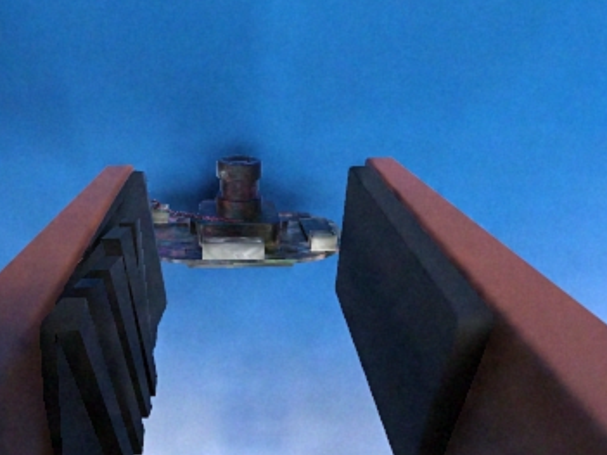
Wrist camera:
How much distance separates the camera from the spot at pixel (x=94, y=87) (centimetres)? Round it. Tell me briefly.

It's roughly 10 centimeters from the lens.

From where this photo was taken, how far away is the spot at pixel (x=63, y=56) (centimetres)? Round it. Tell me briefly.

It's roughly 9 centimeters from the lens.

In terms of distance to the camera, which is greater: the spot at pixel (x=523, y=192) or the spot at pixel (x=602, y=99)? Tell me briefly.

My answer is the spot at pixel (x=523, y=192).

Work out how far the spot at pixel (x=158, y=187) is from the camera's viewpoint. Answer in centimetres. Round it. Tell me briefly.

Looks like 13 centimeters.

